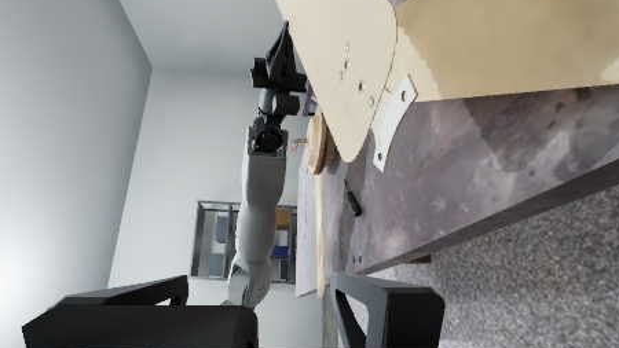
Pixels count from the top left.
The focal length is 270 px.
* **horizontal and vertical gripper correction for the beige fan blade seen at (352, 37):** 0.078 m to the right, 0.173 m up
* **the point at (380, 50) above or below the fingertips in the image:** above
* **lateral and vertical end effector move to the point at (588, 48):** 0.194 m to the right, 0.138 m up
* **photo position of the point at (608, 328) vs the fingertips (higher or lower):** lower
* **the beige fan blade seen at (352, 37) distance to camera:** 0.240 m
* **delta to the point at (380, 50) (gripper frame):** 0.086 m to the right, 0.149 m up, 0.066 m forward
